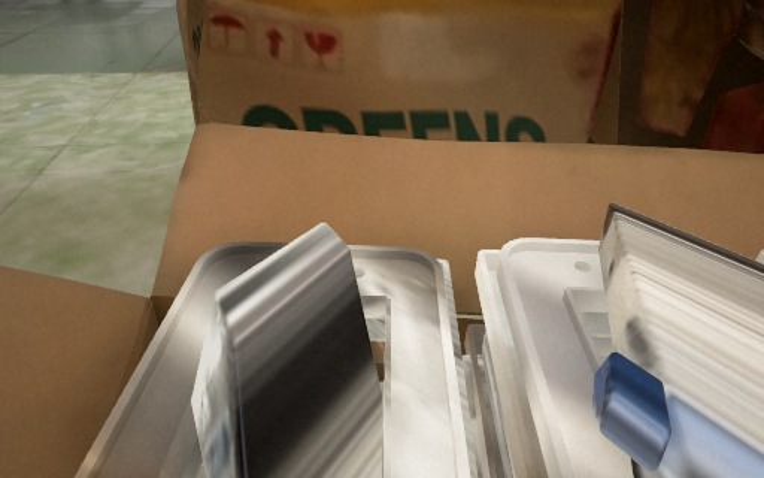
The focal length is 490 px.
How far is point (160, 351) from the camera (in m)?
0.105
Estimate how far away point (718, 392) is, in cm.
7.5
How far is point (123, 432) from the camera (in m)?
0.090
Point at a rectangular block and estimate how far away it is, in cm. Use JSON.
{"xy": [266, 383], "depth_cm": 7.4}
